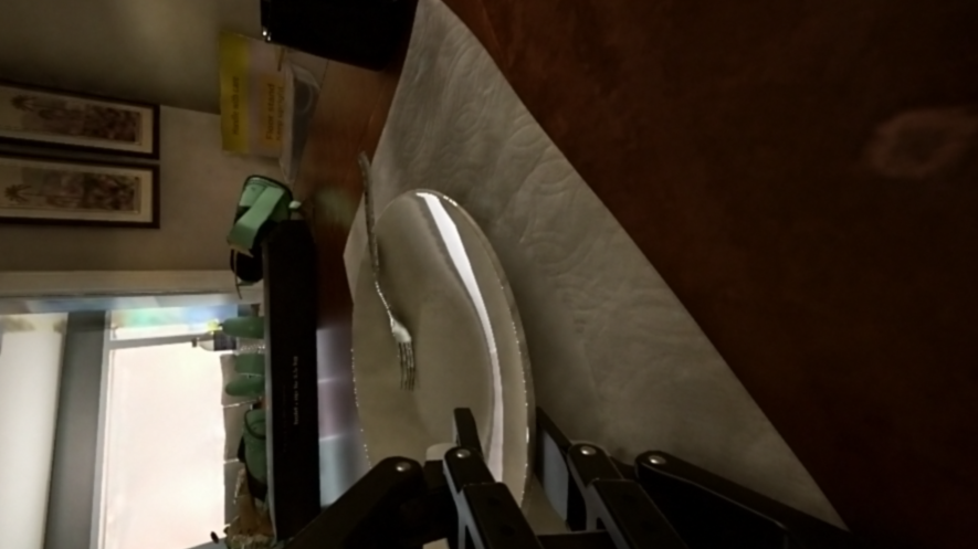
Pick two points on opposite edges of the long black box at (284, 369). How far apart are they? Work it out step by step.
Real size ≈ 7.6 cm
Edges: (265, 370), (316, 369)
Apparent size = sqrt((316 - 265)^2 + (370 - 369)^2) = 51 px
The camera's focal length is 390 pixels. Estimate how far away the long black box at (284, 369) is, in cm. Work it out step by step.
Distance = focal length * real size / apparent size = 390 * 7.6 / 51 = 58.1 cm
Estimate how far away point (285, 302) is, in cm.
56.9
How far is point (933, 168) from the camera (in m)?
0.082
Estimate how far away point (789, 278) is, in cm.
10.3
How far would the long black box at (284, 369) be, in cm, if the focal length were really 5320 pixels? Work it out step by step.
Distance = focal length * real size / apparent size = 5320 * 7.6 / 51 = 792.8 cm
